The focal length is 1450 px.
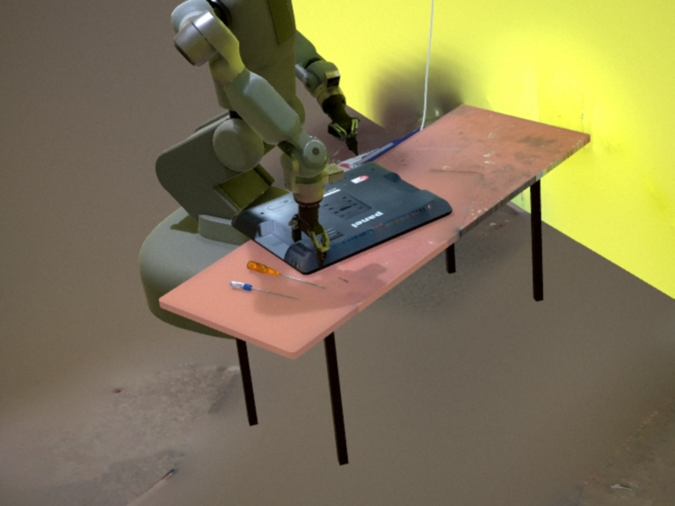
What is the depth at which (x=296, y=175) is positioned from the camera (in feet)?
11.116

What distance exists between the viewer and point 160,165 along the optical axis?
13.341 ft

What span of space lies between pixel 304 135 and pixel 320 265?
0.349 m

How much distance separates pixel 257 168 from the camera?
4.141 meters

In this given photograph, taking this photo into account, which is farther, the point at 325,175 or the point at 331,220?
the point at 331,220

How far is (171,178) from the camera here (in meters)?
4.068

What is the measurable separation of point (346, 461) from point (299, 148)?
2.658 ft

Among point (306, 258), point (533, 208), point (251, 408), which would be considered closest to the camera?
point (306, 258)

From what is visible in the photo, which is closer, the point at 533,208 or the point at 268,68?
the point at 268,68

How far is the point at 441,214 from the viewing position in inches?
144.51

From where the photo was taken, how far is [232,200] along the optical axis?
4.033 metres

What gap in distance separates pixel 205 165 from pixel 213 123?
18.4 centimetres

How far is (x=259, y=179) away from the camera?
413.1 cm

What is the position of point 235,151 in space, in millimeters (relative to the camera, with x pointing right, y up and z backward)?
(-271, 269, -3852)

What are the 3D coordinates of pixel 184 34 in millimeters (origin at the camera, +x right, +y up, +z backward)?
(-342, 487, -3243)

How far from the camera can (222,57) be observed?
3257mm

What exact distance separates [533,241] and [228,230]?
84.8cm
